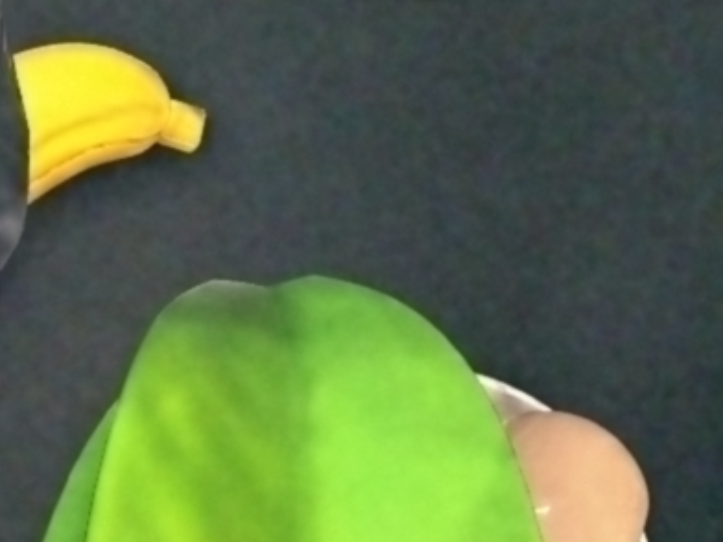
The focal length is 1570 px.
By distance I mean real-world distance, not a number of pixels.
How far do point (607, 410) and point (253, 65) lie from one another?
0.405ft

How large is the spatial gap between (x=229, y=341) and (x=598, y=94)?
0.30 metres

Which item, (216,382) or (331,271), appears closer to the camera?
(216,382)

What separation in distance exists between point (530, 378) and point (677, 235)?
57mm

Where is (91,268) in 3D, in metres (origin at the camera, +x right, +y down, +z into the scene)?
(-0.065, -0.001, 0.373)

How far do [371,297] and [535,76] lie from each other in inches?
11.28

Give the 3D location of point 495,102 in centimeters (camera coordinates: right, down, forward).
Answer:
(3.4, -4.3, 41.0)

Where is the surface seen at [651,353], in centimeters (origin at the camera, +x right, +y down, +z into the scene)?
(7.1, 2.0, 39.1)

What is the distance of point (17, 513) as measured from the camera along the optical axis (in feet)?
1.14

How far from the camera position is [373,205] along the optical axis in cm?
39.2

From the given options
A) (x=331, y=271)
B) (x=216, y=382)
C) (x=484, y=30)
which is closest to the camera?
(x=216, y=382)

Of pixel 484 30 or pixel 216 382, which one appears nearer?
pixel 216 382

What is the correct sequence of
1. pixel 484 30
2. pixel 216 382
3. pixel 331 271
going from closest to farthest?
pixel 216 382 → pixel 331 271 → pixel 484 30

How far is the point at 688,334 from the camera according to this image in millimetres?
395

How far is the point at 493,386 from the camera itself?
14.44 inches

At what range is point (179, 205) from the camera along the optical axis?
38.3 cm

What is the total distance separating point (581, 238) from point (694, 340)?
37mm

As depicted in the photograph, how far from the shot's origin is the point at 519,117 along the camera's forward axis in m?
0.41

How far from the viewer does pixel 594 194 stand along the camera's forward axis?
40.5 centimetres

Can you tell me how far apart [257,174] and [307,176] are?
0.041 ft

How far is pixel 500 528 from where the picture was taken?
11.1cm

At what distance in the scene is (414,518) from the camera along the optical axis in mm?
114
